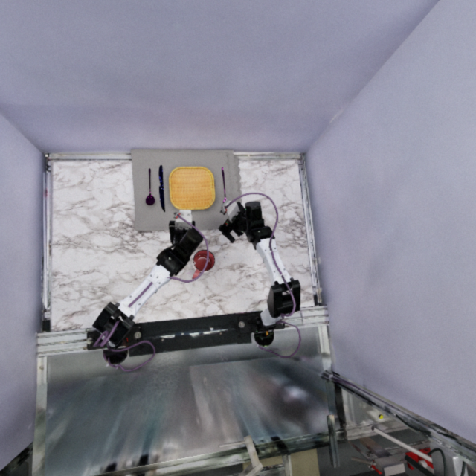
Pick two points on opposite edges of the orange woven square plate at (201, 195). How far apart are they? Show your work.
True span ≈ 20.2 cm
Edge pixels: (169, 188), (214, 188)
Span in the image = 214 - 169 = 45 px
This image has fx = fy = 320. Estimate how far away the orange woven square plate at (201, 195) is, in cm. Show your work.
Depth = focal length · true span / span in the image = 320 · 20.2 / 45 = 143.6 cm
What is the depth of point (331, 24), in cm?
79.8
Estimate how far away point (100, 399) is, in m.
1.225
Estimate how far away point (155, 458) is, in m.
1.223
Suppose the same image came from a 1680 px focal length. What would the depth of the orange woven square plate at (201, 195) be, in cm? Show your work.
Depth = focal length · true span / span in the image = 1680 · 20.2 / 45 = 754.1 cm
